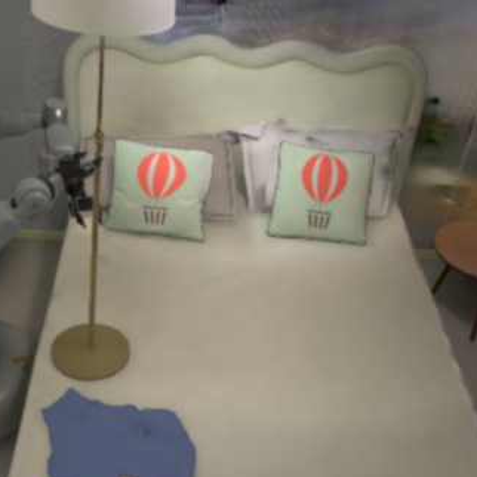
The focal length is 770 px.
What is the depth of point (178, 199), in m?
3.265
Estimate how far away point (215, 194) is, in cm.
341.5
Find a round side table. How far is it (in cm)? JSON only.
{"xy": [445, 243], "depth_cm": 357.0}
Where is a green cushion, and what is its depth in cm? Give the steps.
Position in the image: (307, 182)
Edge pixels: (275, 188), (368, 201)
Span in pixels = √((368 - 275)² + (201 - 188)²) = 94 px
True span ≈ 40.4 cm
Depth = focal length × true span / span in pixels = 770 × 40.4 / 94 = 330.9 cm
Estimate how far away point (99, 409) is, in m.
2.493
